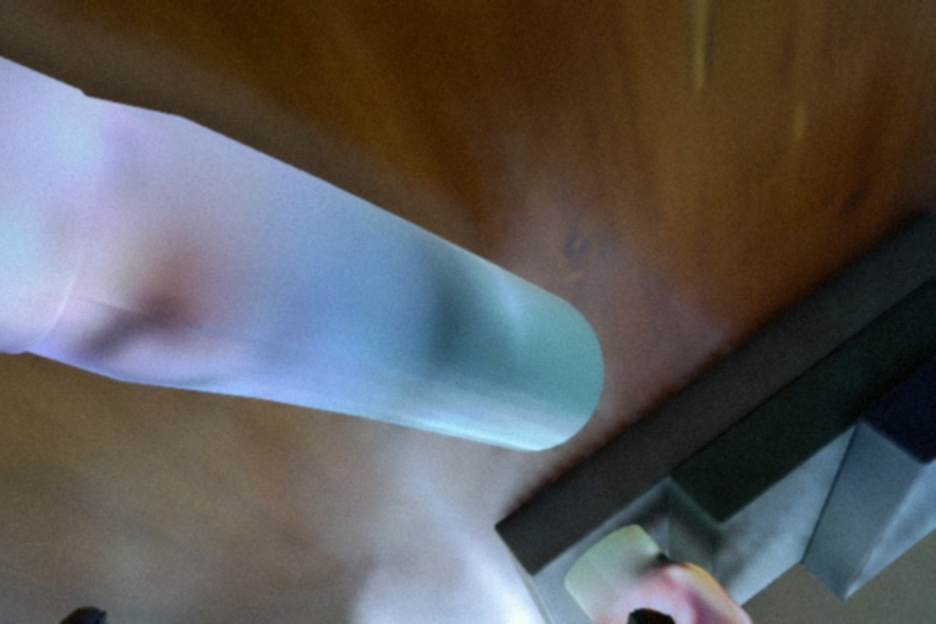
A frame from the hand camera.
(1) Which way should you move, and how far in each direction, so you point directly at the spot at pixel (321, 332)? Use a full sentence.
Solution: The planar move that aligns the end effector with the spot at pixel (321, 332) is 0.7 centimetres to the left and 3.5 centimetres up.
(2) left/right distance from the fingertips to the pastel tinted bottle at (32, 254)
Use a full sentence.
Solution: Laterally, the pastel tinted bottle at (32, 254) lies away from the gripper tips by 3.5 centimetres to the left.
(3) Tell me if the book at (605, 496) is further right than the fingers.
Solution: yes
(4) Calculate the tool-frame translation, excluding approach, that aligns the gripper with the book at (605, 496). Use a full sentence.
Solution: Move the gripper 9.1 centimetres to the right and 10.6 centimetres down.
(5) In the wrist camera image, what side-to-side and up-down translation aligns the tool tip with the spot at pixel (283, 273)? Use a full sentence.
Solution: The alignment correction needed for the spot at pixel (283, 273) in the tool frame is 1.1 centimetres to the left and 4.5 centimetres up.
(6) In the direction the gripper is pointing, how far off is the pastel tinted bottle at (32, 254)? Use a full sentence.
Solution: In the pointing direction, the distance still to close between the jaws and the pastel tinted bottle at (32, 254) is 0.5 centimetres.
